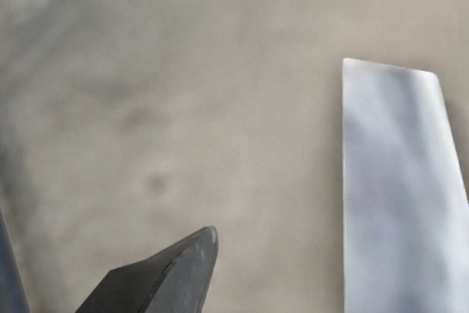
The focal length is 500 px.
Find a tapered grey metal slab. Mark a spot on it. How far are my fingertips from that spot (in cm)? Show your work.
Where the fingertips would meet: at (367, 217), depth ≈ 13.5 cm
Tapered grey metal slab: at (395, 116), depth ≈ 22.7 cm
Forward = object depth − fingertip depth = 22.7 − 13.5 = 9.2 cm
Right of the fingertips ≈ 2.4 cm
Down from the fingertips ≈ -2.9 cm
Straight-line distance = √(forward² + right² + down²) = √(9.2² + 2.4² + (-2.9)²) = 9.9 cm
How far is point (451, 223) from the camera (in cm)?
20.4
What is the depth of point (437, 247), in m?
0.20
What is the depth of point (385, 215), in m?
0.21
